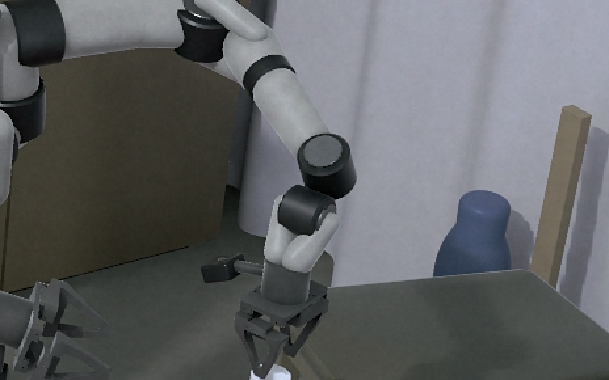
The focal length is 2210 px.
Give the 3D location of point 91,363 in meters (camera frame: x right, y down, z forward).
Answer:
(-0.235, 0.191, 2.427)

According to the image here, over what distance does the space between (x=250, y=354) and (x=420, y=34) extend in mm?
1167

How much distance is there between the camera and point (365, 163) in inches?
149.84

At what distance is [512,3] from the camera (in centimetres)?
344.7

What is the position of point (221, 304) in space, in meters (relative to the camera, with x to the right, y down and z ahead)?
(-0.146, 0.202, 3.880)

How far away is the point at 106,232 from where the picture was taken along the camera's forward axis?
3813mm

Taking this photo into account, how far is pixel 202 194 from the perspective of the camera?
3.92 m

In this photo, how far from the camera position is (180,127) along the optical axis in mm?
3815

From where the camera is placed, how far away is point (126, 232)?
12.610 feet

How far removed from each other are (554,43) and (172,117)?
0.72 metres

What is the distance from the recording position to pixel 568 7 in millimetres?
3409

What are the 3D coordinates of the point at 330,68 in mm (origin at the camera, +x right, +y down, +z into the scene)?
(46, -217, 3936)

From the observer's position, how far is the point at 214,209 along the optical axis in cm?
395.8

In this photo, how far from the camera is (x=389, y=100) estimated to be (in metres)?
3.74
